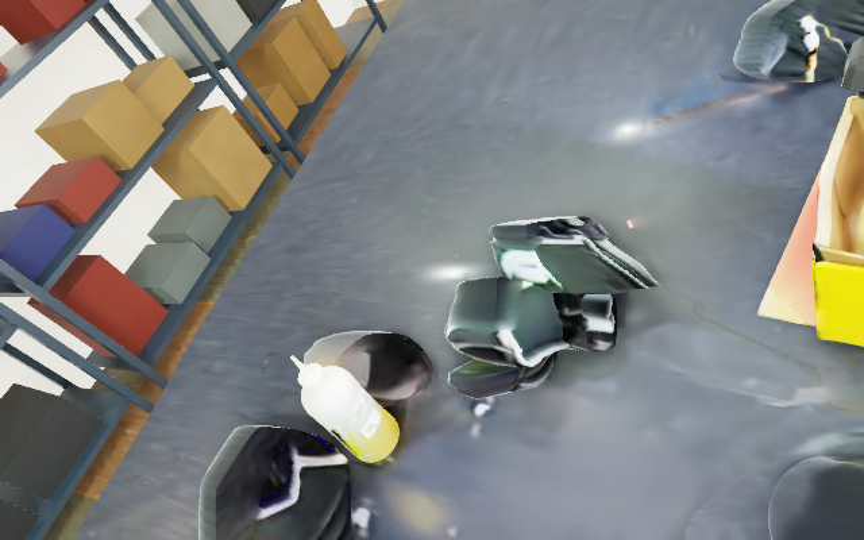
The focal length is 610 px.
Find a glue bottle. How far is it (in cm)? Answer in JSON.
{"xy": [319, 388], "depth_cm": 66.5}
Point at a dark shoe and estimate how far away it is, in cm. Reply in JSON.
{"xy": [513, 338], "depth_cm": 68.9}
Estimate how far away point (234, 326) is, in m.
1.045
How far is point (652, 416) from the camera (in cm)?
63.7
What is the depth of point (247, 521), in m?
0.701
